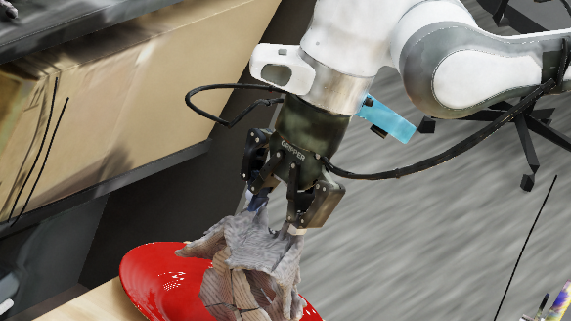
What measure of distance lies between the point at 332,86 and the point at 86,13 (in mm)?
601

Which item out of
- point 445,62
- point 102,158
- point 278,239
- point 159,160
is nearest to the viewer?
point 445,62

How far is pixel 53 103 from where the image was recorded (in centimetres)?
272.5

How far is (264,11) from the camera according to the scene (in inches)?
129.19

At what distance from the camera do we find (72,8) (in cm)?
259.3

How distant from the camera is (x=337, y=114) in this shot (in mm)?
2122

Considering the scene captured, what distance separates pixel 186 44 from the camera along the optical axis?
10.073 feet

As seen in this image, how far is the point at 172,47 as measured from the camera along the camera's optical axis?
3028mm

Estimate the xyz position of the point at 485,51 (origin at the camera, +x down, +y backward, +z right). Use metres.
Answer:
(-0.110, -2.020, 0.203)

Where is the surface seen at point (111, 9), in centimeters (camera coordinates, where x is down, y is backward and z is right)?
(-20.1, -264.7, -23.0)

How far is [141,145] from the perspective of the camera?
3.181 metres

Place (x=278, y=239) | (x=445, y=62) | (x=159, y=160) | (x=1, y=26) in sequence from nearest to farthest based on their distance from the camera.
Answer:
(x=445, y=62), (x=278, y=239), (x=1, y=26), (x=159, y=160)

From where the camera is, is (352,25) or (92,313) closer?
(352,25)

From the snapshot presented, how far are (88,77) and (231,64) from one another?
1.707 ft

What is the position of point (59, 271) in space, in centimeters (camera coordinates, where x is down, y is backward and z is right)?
(19.6, -352.2, -40.0)

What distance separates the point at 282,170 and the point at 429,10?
244mm

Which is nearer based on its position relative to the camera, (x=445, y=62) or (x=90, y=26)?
(x=445, y=62)

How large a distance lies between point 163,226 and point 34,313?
0.273 metres

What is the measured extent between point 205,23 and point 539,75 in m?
1.111

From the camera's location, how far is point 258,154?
2.215 metres

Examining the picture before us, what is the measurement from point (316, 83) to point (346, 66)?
0.037 metres

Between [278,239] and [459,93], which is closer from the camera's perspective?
[459,93]

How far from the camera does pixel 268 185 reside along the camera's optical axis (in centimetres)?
219.3
